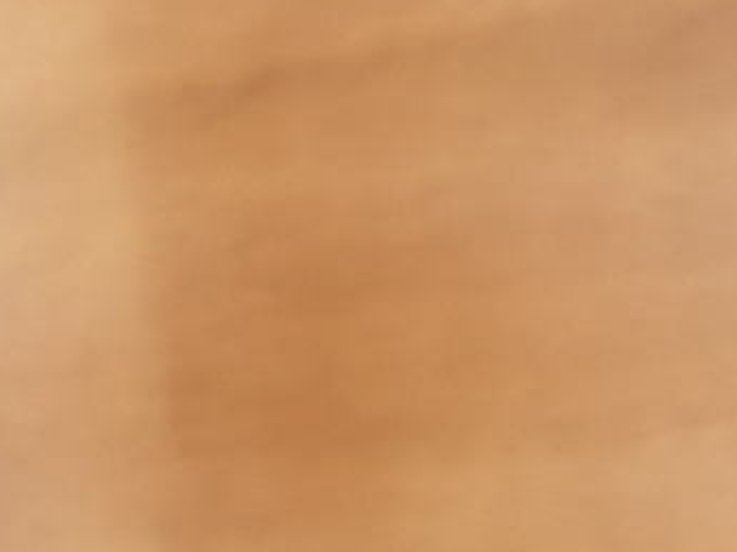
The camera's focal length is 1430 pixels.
### Camera distance of the spot at [409, 368]? Give it in inches. Format: JSON
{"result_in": 5.3}

### From the camera, how far is the spot at [448, 74]? Give it in inches. Format: JSON
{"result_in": 5.0}

### Give the depth of the spot at [7, 462] relative to the camera. Give it in inches. Format: JSON
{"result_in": 5.3}

